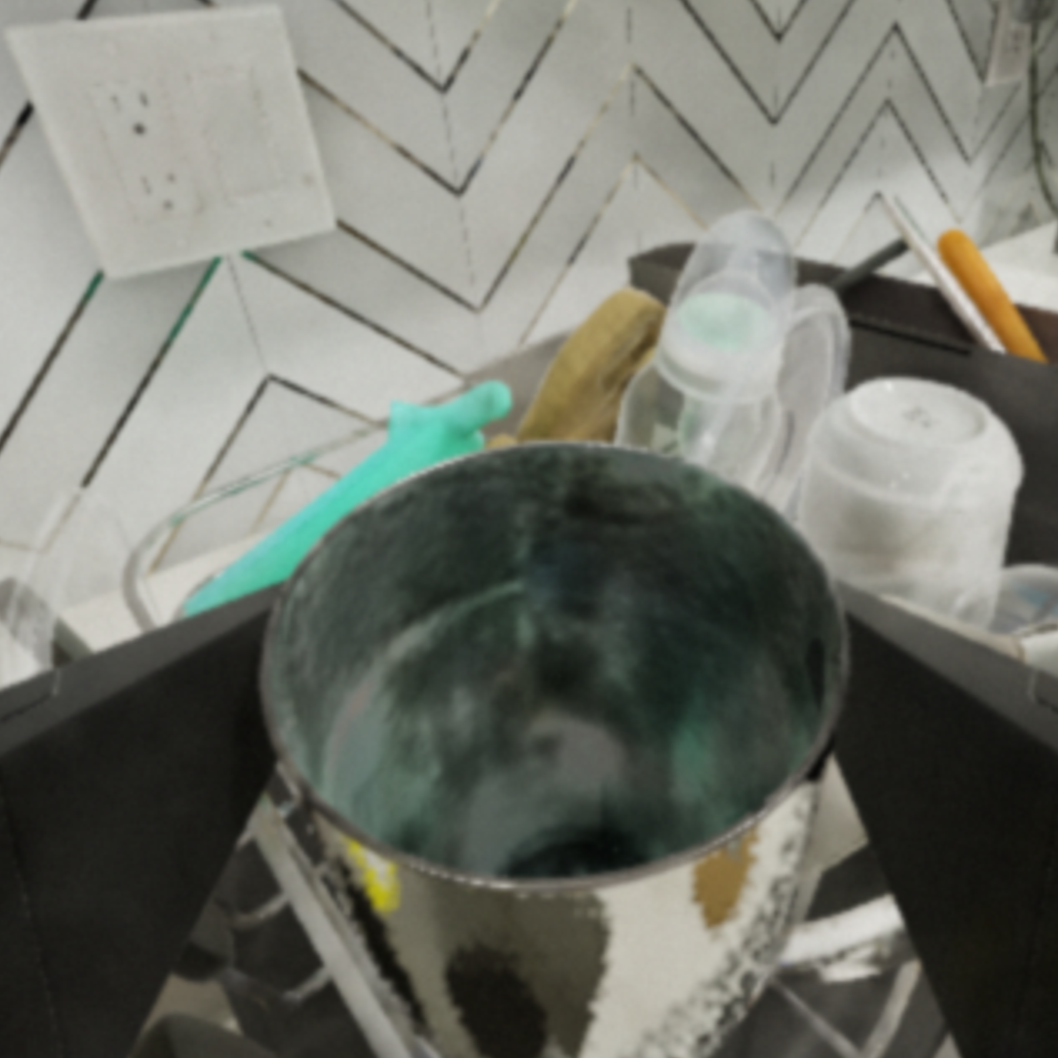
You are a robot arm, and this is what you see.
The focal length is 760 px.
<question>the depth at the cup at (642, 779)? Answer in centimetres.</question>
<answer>Approx. 15.5 cm</answer>
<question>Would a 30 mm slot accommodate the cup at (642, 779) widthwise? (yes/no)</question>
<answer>No</answer>
